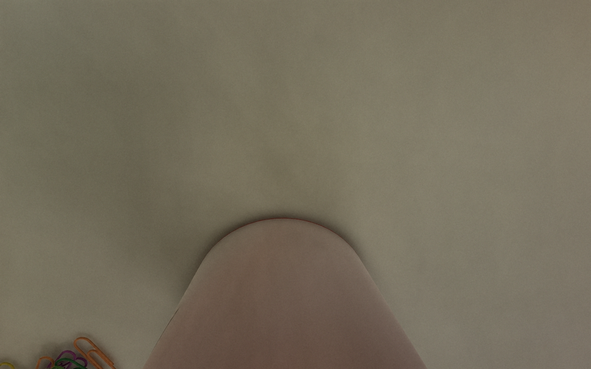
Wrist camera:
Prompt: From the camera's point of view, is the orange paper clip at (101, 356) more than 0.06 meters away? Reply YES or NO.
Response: YES.

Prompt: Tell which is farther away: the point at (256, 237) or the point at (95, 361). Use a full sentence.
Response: Between the point at (256, 237) and the point at (95, 361), the one lying at greater depth is the point at (95, 361).

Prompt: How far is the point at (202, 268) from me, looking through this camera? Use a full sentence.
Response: Looking through the camera, the point at (202, 268) is about 0.105 meters away.

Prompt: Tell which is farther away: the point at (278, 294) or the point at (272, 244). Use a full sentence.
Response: In this photo, of the point at (278, 294) and the point at (272, 244), the more distant one is the point at (272, 244).

